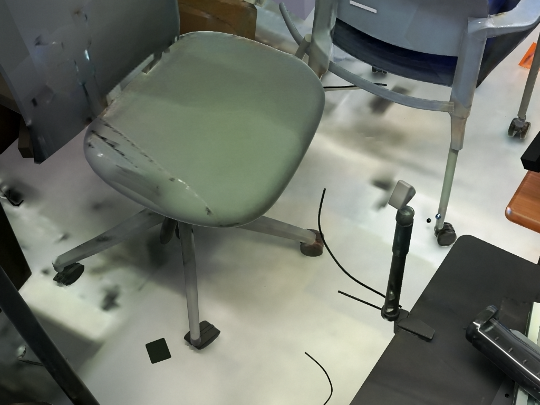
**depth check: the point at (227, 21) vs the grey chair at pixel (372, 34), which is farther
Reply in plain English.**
The point at (227, 21) sits farther back.

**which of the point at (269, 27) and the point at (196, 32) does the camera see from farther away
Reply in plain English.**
I'd go with the point at (269, 27).

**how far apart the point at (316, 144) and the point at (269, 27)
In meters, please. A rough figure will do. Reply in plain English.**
That's roughly 0.6m.

